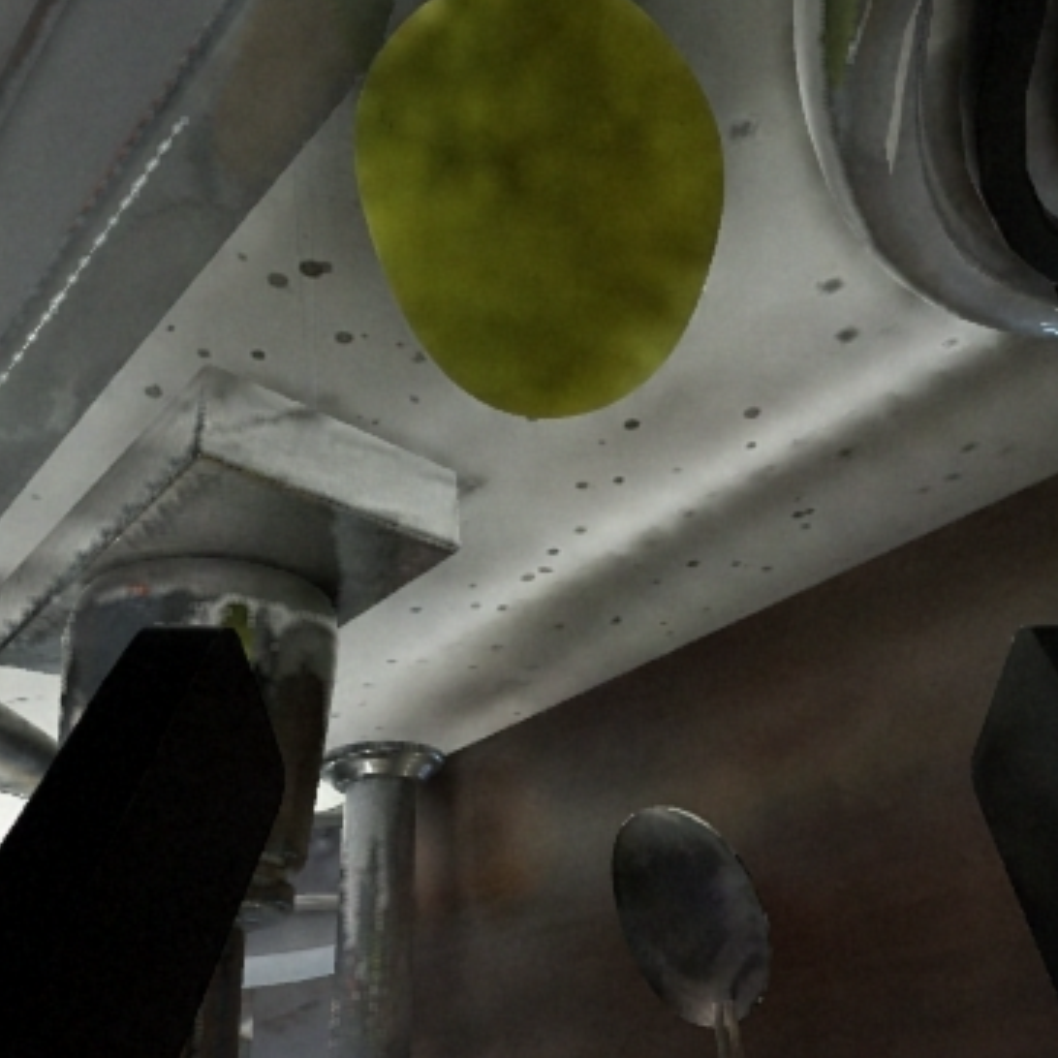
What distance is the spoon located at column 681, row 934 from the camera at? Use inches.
Roughly 6.8 inches.
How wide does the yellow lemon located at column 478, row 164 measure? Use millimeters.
Probably around 40 millimeters.
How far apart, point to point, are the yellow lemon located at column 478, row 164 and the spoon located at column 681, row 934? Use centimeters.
Around 14.9 centimeters.
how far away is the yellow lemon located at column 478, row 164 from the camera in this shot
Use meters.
It's roughly 0.077 meters from the lens.
